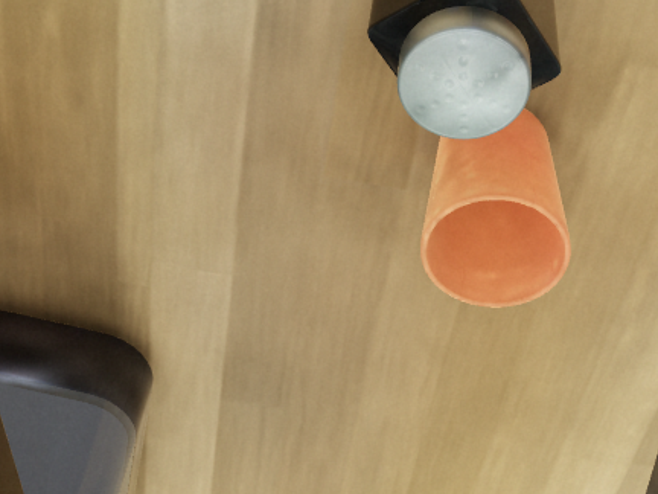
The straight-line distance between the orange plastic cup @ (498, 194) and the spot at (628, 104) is 0.065 metres.
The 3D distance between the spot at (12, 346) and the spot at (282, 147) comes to 0.128 metres.
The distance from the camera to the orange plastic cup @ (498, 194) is 0.290 metres.
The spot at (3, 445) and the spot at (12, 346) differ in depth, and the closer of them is the spot at (3, 445).
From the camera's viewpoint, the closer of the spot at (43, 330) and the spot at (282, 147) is the spot at (282, 147).
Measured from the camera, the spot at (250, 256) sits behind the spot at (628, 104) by 0.056 metres.
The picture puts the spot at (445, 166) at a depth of 0.313 metres.
